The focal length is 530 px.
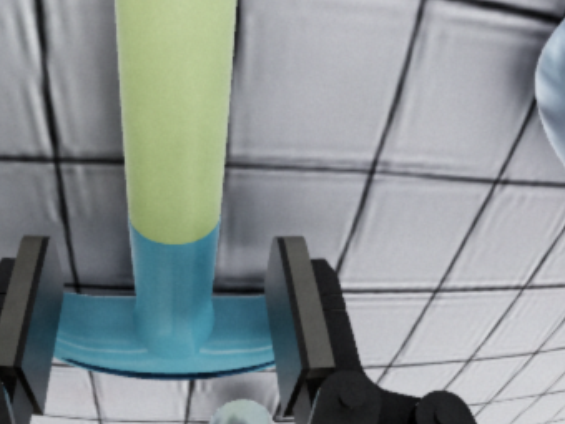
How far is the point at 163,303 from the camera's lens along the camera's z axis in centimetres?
12.2

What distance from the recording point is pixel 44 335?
0.346ft

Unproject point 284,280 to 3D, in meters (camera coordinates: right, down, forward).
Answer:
(0.001, 0.014, 0.114)

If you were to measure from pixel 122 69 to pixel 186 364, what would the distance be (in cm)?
8.7

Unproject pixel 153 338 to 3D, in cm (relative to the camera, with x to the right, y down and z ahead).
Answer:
(-3.3, 3.3, 13.3)

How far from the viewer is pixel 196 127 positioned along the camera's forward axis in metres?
0.090

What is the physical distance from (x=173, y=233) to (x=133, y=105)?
30 mm

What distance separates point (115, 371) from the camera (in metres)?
0.140

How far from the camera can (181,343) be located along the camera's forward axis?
134 mm

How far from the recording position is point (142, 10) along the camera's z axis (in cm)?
7.4

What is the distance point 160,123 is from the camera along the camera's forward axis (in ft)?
0.287

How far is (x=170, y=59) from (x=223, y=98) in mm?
14

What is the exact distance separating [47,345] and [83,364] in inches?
1.25

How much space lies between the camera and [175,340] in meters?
0.132

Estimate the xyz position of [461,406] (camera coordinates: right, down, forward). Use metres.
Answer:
(0.036, 0.037, 0.095)

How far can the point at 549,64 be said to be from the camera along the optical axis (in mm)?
103

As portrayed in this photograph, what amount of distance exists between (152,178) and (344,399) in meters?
0.054

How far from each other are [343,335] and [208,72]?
60 mm
